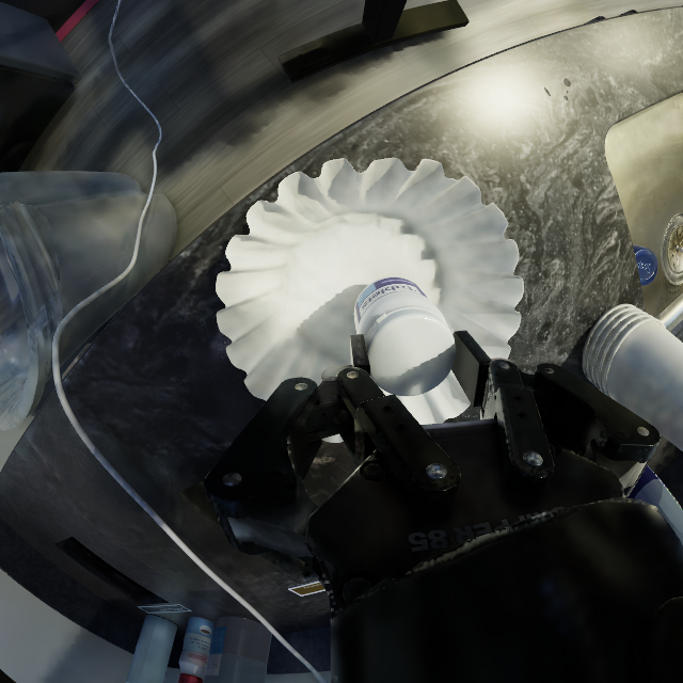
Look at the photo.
Input: Could you tell me how far apart the white cable at 80,433 and pixel 496,348 really are?
Output: Best guess: 38.3 centimetres.
Input: how far away is the white cable at 80,433 from the camera in this shot
Output: Somewhere near 27.4 centimetres.
Input: Straight-line distance, pixel 551,63 to pixel 121,183?
Output: Just about 107.7 centimetres.
Input: Guess how far pixel 551,63 is from the lens.
Output: I'd say 16.7 centimetres.
Input: Which sits further from the lens, pixel 275,603 or pixel 147,342?
Output: Pixel 275,603 lies farther out.
Input: i need the depth for pixel 45,493
Output: Somewhere near 36.3 centimetres.
Input: I'd like the distance from the camera to pixel 496,348.
Output: Depth: 20.7 centimetres.
